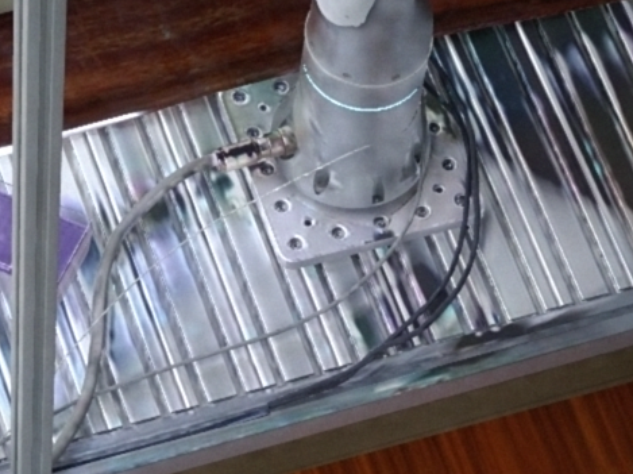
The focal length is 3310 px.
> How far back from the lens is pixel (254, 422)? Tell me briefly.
About 3.26 metres from the camera.
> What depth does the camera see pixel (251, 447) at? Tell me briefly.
Roughly 3.28 metres.
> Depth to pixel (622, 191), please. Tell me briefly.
It's 3.43 metres away.
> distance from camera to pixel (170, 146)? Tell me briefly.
Maybe 3.42 metres.
